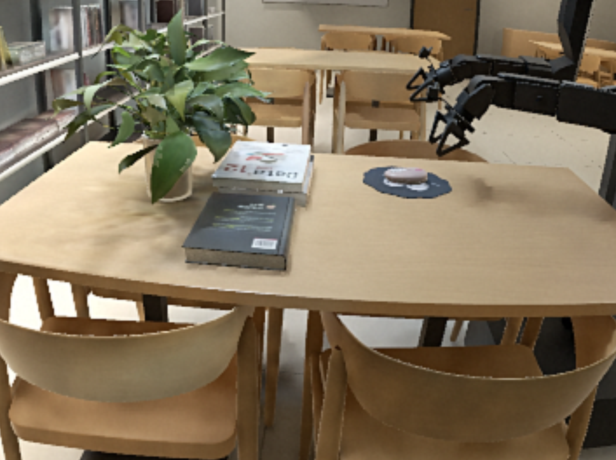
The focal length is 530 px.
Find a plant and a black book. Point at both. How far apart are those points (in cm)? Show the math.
Plant: at (177, 79), depth: about 102.5 cm
Black book: at (234, 227), depth: about 93.3 cm
Difference in the image plane: about 30.1 cm
Depth difference = 102.5 - 93.3 = 9.2 cm
Distance = sqrt(difference in the image plane^2 + depth difference^2) = sqrt(30.1^2 + 9.2^2) = 31.5 cm
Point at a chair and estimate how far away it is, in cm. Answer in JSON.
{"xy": [63, 373], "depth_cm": 72.3}
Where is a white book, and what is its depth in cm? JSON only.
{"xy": [267, 168], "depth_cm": 116.2}
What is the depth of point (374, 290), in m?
0.79
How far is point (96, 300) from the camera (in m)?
2.02
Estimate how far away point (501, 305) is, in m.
0.73
